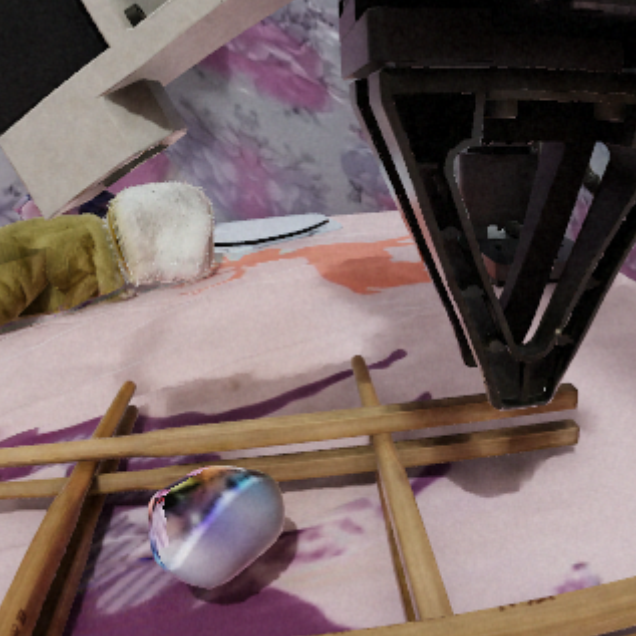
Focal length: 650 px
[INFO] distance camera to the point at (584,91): 10cm
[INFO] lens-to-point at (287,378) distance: 28cm
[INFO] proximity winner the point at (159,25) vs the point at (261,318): the point at (159,25)
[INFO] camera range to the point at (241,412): 25cm
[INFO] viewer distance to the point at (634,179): 11cm
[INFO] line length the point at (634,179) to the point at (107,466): 18cm
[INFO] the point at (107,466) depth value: 20cm
